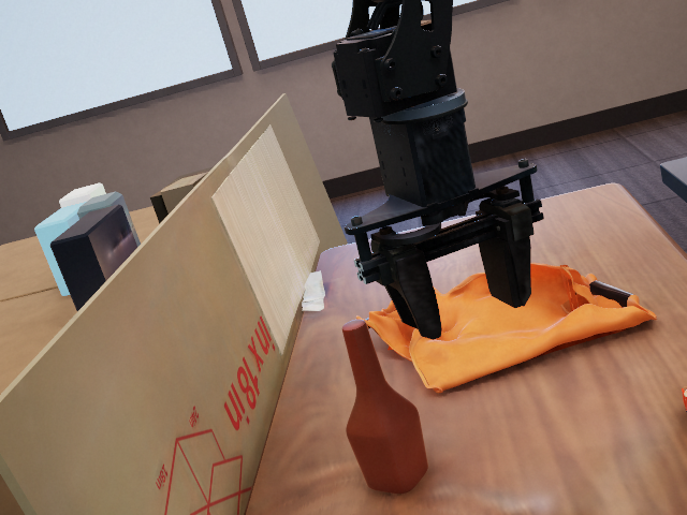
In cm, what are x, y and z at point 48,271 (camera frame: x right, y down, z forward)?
(-28.9, 1.4, 80.5)

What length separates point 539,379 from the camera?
1.810 ft

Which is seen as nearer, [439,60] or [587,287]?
[439,60]

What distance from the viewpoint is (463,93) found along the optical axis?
1.196 feet

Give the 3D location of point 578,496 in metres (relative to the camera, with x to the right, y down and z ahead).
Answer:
(0.123, 0.125, 0.431)

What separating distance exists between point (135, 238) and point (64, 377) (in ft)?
1.078

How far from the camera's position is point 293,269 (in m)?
0.817

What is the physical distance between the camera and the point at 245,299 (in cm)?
64.9

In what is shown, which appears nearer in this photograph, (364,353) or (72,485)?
(72,485)

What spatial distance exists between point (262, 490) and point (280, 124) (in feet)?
1.871

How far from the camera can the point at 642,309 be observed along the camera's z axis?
1.927ft

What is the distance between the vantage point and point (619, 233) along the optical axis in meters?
0.754

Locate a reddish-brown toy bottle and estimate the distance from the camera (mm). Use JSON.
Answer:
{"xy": [380, 425], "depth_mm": 459}

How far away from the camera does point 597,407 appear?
19.78 inches

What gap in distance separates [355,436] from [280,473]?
8.6cm

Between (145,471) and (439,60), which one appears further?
(145,471)

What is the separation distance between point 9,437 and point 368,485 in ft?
0.748

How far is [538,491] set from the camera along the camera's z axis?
0.443 meters
